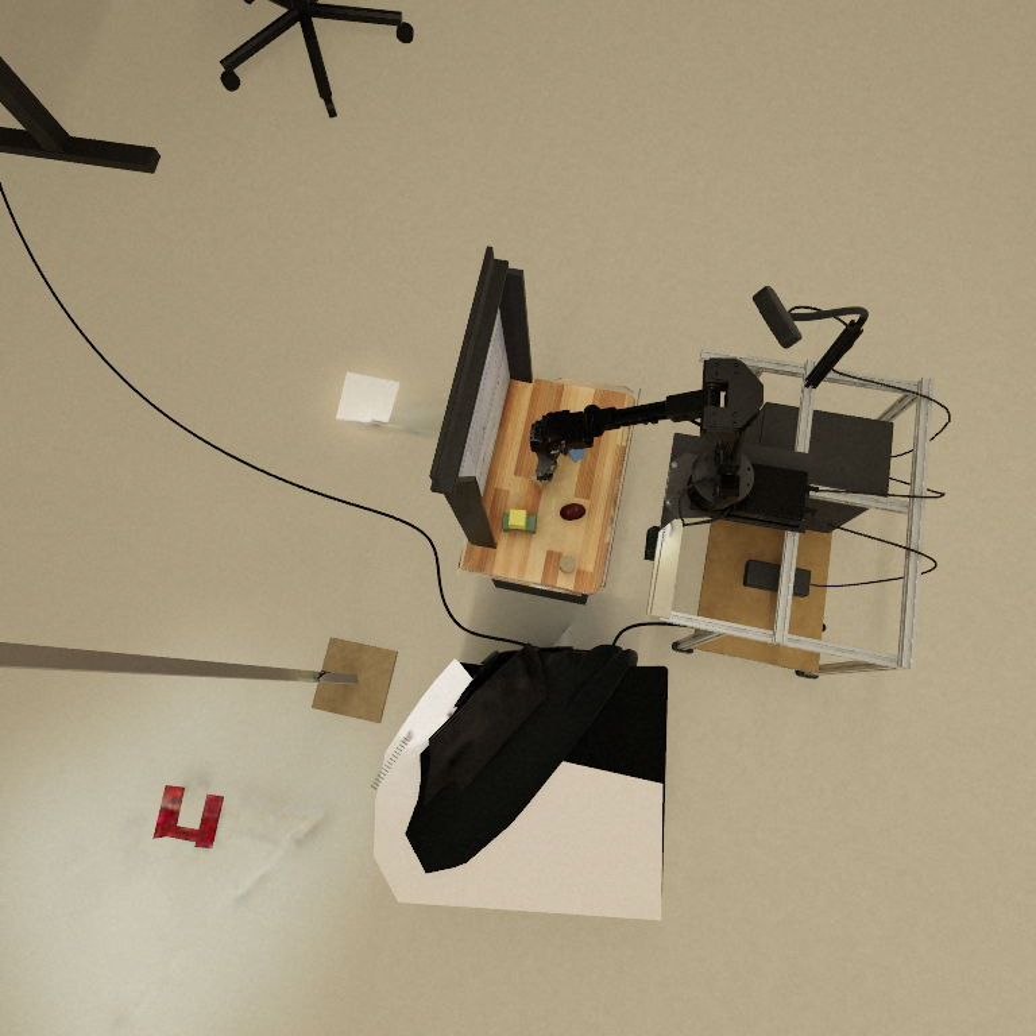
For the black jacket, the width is 21 cm.
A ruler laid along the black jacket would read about 44 cm.
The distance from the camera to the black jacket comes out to 118 cm.
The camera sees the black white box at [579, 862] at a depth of 115 cm.
